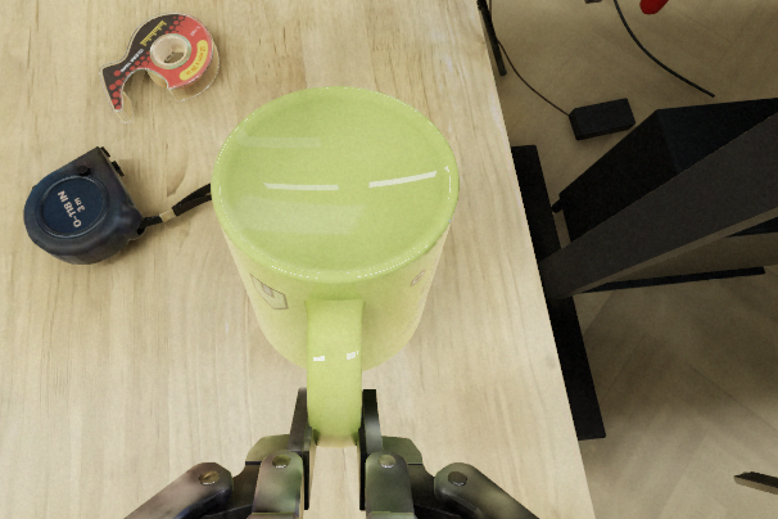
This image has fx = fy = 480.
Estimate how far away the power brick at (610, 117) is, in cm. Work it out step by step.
True size ≈ 13.2 cm
Opposite edges: (571, 125), (632, 113)
Apparent size = √((632 − 571)² + (125 − 113)²) = 62 px
Distance from the camera = focal length × true size ÷ apparent size = 480 × 13.2 ÷ 62 = 102.2 cm
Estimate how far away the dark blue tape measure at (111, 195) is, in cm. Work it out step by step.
True size ≈ 6.3 cm
Opposite edges: (87, 153), (136, 238)
Apparent size = √((136 − 87)² + (238 − 153)²) = 98 px
Distance from the camera = focal length × true size ÷ apparent size = 480 × 6.3 ÷ 98 = 30.9 cm
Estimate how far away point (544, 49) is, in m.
1.156
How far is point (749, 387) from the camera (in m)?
0.938
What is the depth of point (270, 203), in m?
0.160
